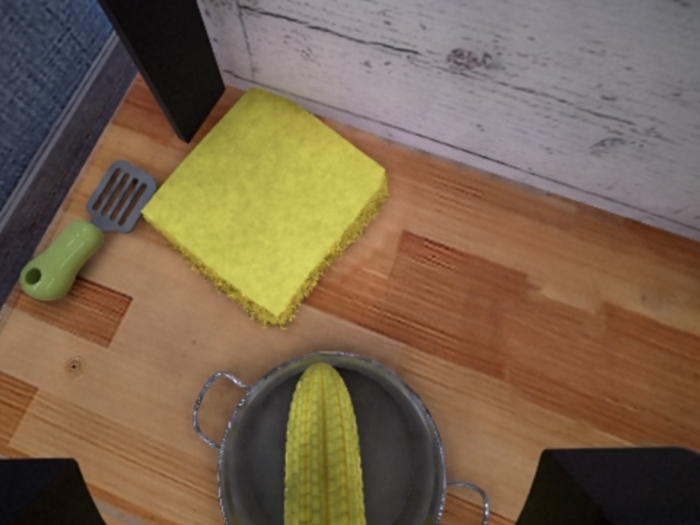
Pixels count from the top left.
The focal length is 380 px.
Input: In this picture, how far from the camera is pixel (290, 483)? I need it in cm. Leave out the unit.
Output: 15.7
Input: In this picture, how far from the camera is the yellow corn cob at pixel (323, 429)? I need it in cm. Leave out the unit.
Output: 16.1
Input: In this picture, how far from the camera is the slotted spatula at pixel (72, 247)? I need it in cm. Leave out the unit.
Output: 18.6
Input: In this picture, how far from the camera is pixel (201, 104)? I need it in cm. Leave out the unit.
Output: 21.4
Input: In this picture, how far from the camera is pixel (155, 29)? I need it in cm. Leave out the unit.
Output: 15.2
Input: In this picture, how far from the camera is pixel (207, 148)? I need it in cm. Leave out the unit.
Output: 21.5
